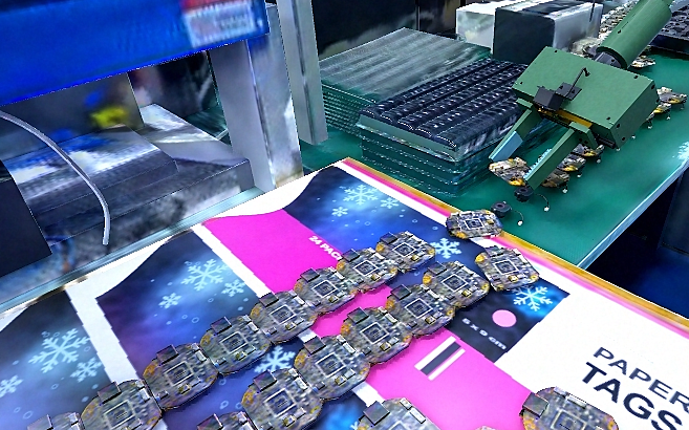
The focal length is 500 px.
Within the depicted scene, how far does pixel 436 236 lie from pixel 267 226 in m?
0.194

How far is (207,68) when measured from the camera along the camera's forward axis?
0.978m

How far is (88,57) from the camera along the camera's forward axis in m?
0.474

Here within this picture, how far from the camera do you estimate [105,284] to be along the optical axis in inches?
20.44

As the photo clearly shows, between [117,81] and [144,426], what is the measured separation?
23.41 inches

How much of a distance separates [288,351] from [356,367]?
6.3cm

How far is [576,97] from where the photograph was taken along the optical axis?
1.859 feet

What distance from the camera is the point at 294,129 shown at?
669 mm

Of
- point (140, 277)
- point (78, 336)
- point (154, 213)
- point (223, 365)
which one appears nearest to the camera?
point (223, 365)

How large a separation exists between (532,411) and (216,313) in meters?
0.283

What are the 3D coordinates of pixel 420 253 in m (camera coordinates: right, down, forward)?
(0.077, 0.039, 0.503)

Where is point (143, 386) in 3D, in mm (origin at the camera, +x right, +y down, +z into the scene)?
(-157, 134, 400)

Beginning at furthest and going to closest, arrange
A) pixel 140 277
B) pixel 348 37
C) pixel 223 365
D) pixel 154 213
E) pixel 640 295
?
pixel 640 295, pixel 348 37, pixel 154 213, pixel 140 277, pixel 223 365

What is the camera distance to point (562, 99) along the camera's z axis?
1.842 feet

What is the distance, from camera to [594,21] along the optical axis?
848 mm

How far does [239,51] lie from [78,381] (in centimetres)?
38.6

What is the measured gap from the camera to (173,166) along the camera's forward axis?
0.692 meters

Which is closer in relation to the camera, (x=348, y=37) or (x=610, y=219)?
(x=610, y=219)

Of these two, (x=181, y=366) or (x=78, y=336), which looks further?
(x=78, y=336)

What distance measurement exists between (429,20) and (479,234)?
899 millimetres

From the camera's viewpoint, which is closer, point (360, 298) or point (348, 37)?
point (360, 298)

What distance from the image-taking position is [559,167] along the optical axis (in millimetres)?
671

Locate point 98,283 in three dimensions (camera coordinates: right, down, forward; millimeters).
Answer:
(-251, 70, 522)
